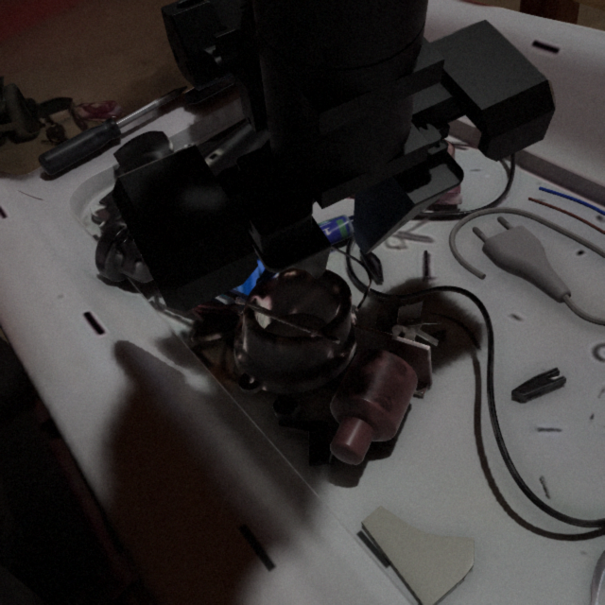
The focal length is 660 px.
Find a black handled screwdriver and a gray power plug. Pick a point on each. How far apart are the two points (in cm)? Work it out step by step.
Black handled screwdriver: at (103, 132), depth: about 55.1 cm
Gray power plug: at (512, 258), depth: about 38.6 cm
Difference across the image: about 31.4 cm
Depth difference = 55.1 - 38.6 = 16.5 cm
Distance = sqrt(difference across the image^2 + depth difference^2) = sqrt(31.4^2 + 16.5^2) = 35.5 cm
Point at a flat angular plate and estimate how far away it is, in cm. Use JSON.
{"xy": [419, 564], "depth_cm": 28.3}
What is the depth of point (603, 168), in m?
0.425
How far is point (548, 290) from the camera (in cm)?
37.0
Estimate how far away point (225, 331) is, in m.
0.397
